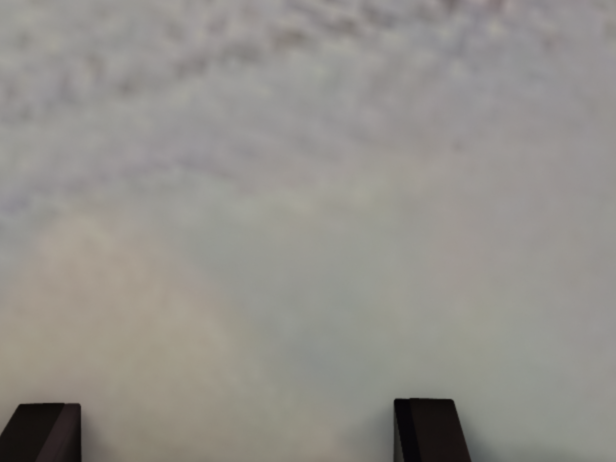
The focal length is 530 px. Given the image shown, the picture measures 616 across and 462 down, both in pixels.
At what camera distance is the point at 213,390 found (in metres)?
0.06

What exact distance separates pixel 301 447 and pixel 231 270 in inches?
0.88

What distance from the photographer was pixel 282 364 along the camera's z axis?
6.1cm

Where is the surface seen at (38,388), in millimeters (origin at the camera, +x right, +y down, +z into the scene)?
(-31, 18, 60)

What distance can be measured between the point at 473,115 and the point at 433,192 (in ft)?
0.03

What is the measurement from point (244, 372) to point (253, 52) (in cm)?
3.8

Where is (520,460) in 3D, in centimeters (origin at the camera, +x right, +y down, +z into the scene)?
(2.5, 2.7, 6.1)

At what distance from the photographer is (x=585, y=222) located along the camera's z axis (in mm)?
61

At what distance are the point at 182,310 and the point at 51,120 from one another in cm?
2.6

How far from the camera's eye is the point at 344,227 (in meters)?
0.06

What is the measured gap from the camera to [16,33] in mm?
60

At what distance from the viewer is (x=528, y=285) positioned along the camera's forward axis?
0.06 m

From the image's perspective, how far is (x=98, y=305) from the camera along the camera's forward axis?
0.199 feet

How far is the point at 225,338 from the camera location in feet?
0.20

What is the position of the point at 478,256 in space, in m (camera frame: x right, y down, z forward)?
(0.020, 0.003, 0.062)

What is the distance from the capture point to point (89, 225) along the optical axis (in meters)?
0.06
